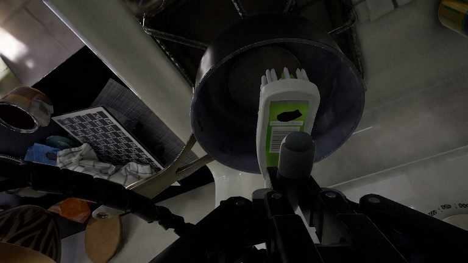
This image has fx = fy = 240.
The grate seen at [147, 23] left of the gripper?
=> yes
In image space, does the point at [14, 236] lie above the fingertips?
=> no
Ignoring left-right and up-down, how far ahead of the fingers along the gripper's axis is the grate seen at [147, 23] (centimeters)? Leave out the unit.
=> 13.4
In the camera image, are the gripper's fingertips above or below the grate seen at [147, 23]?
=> below
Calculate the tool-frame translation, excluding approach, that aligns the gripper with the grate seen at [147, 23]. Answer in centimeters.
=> 13.1 left / 12.3 up
